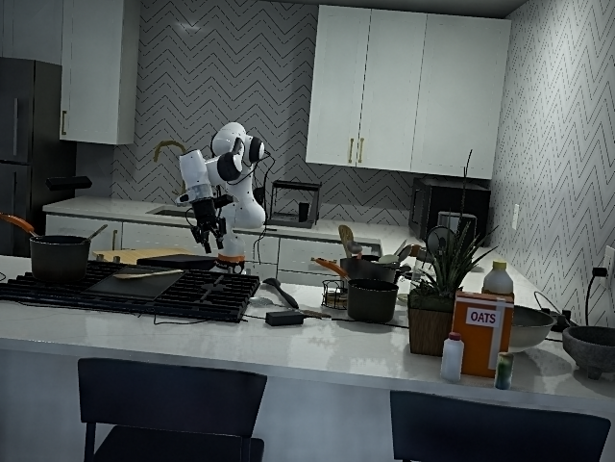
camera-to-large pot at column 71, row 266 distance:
8 feet
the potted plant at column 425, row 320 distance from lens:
6 feet
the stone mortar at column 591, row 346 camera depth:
6 feet
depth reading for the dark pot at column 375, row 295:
7 feet
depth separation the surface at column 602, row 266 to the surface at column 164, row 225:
6 feet
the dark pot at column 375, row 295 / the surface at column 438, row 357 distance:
1 foot
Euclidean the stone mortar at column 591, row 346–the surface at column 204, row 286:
4 feet
